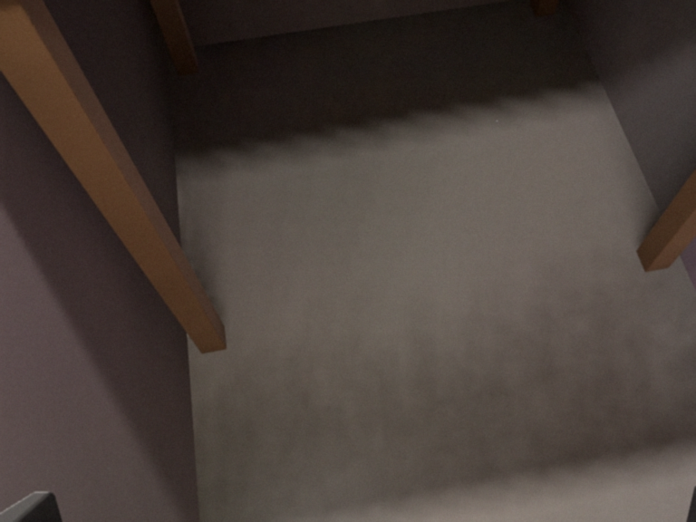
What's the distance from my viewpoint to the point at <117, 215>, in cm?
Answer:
roughly 67.0 centimeters
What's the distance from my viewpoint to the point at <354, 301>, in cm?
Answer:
roughly 106.5 centimeters
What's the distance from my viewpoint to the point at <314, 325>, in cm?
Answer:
roughly 104.9 centimeters
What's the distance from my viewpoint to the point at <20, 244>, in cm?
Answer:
roughly 51.4 centimeters
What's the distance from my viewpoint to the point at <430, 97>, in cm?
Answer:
roughly 124.6 centimeters
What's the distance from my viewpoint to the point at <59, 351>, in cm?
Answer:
roughly 55.2 centimeters
